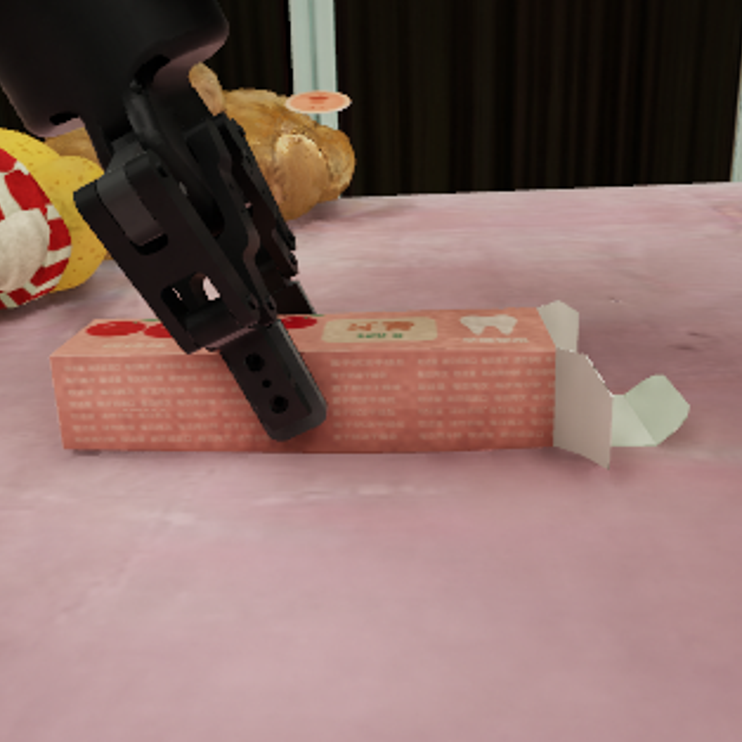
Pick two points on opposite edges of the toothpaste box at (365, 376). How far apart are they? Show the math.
True size ≈ 22.4 cm
Endpoints: (49, 365), (675, 388)
Size in pixels = sqrt((675 - 49)^2 + (388 - 365)^2) = 626 px
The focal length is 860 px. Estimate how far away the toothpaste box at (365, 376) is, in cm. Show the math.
Distance from the camera = focal length * true size / size in pixels = 860 * 22.4 / 626 = 30.8 cm
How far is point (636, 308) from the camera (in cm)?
43.4
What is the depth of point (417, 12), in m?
1.127
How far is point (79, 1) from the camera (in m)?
0.244
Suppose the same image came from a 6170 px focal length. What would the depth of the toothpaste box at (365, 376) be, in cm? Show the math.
Distance from the camera = focal length * true size / size in pixels = 6170 * 22.4 / 626 = 220.8 cm
